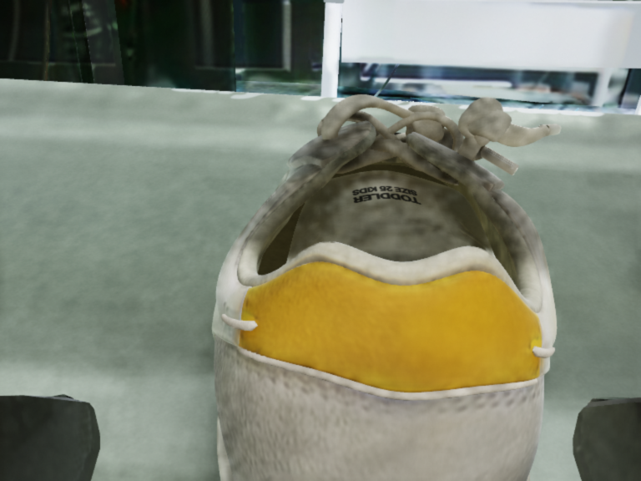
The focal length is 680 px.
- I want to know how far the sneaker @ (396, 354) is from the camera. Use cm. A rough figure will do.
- approx. 9 cm
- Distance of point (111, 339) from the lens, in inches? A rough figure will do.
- approx. 7 in
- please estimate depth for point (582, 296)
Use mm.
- approx. 212 mm
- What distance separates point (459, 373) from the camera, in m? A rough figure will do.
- approx. 0.09 m
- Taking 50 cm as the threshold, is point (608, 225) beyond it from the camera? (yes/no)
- no
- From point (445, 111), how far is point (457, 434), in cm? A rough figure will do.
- approx. 24 cm
